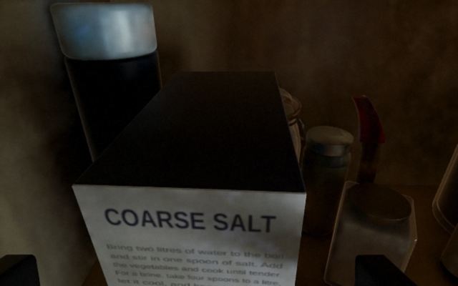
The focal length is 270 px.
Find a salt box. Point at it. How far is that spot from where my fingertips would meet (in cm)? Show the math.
Where the fingertips would meet: pixel (201, 263), depth ≈ 8.8 cm
Salt box: pixel (217, 185), depth ≈ 8.0 cm
Ahead = object depth - fingertip depth = 8.0 - 8.8 = -0.8 cm
Right of the fingertips ≈ 0.5 cm
Down from the fingertips ≈ -2.6 cm
Distance = √(ahead² + right² + down²) = √((-0.8)² + 0.5² + (-2.6)²) = 2.8 cm
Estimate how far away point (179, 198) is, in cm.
8.1
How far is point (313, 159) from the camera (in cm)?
24.1
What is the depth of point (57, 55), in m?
0.19
